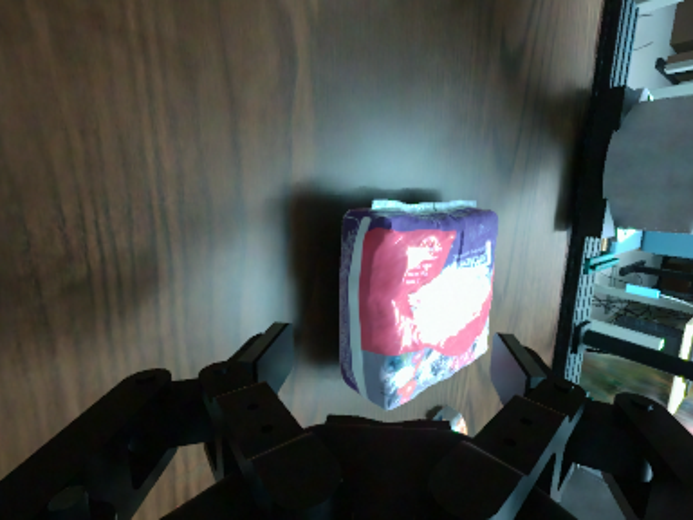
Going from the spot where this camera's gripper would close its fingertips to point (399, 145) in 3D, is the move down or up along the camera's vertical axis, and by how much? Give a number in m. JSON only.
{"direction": "up", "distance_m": 0.121}

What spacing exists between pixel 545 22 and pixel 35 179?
417 mm

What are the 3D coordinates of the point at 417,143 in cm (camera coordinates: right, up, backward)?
(5.6, 8.9, -25.6)

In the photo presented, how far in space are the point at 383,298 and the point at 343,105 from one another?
0.408ft

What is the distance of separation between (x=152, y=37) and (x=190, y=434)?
0.164m

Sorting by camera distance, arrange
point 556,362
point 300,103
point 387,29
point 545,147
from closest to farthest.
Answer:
1. point 300,103
2. point 387,29
3. point 545,147
4. point 556,362

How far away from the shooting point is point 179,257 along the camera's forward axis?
0.185 meters

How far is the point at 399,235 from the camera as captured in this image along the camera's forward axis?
181mm

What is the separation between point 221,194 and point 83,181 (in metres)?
0.054

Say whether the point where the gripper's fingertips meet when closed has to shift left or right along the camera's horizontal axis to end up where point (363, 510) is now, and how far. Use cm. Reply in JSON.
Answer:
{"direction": "left", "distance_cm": 1.8}

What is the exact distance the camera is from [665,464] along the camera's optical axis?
0.211 feet

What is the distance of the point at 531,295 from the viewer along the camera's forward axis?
1.310ft

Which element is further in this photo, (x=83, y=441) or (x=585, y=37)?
(x=585, y=37)

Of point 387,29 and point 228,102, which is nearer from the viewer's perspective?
point 228,102

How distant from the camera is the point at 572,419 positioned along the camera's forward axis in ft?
0.259

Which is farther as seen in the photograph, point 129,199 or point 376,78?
point 376,78

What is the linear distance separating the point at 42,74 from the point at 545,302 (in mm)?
491

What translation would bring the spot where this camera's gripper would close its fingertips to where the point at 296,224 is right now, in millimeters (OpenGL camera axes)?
(-50, 58, -65)

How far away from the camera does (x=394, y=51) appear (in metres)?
0.230

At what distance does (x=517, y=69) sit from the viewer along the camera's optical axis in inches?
12.03

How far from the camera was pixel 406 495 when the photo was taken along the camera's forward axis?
6.2 cm

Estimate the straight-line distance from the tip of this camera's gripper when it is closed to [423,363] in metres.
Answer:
0.079

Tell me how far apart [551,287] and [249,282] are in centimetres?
40.0

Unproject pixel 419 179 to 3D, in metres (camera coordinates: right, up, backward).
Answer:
(0.060, 0.063, -0.263)

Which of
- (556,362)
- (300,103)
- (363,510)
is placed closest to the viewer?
(363,510)

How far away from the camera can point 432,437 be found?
0.251 feet

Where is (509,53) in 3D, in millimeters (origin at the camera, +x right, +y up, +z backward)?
(152, 190, -296)
